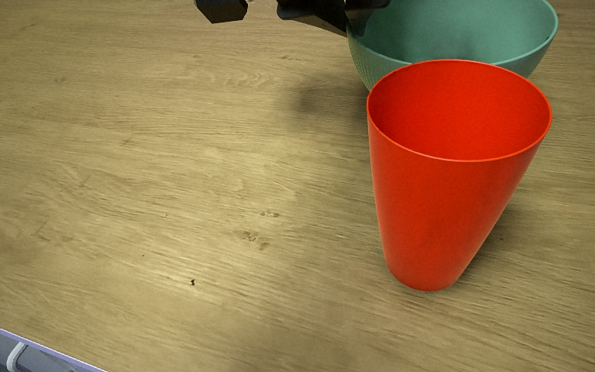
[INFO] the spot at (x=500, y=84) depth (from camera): 202 millimetres
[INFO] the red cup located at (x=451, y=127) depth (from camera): 234 millimetres
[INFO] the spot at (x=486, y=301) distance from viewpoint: 249 millimetres
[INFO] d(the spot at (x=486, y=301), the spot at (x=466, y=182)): 124 millimetres
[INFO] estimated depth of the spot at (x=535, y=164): 324 millimetres
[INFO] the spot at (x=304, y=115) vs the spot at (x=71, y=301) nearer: the spot at (x=71, y=301)
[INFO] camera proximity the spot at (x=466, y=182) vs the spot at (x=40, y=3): the spot at (x=466, y=182)
